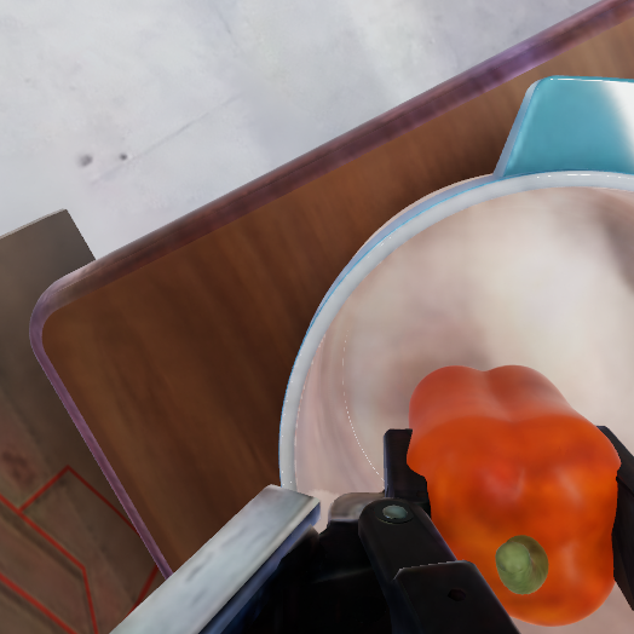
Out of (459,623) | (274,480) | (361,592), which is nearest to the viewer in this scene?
(459,623)

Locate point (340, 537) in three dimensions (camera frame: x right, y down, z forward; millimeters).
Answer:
(4, 38, 126)

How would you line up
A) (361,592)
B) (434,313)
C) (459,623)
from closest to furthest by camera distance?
1. (459,623)
2. (361,592)
3. (434,313)

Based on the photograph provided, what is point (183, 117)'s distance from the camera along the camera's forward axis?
3.101ft

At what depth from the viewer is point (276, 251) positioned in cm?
20.6

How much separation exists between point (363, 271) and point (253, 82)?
2.760 feet

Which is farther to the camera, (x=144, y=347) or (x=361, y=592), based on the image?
(x=144, y=347)

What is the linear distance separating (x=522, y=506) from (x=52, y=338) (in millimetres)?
147

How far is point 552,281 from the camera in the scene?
0.652ft

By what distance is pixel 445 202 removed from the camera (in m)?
0.140

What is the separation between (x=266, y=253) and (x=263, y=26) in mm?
788

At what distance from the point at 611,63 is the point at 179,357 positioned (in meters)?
0.150

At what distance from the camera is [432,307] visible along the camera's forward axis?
0.204 metres

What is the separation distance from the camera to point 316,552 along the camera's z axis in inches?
4.61

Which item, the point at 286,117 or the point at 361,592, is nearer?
the point at 361,592

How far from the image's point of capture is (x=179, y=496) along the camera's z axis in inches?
8.99

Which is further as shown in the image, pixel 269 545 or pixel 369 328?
pixel 369 328

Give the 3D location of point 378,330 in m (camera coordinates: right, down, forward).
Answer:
(0.018, 0.004, 0.207)

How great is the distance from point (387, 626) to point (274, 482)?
0.106 metres

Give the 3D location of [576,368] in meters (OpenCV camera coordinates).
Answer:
(0.075, 0.015, 0.205)

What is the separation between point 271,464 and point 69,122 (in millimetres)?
865

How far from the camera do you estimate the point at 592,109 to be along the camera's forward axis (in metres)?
0.138

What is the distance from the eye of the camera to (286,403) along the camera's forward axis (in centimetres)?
15.3
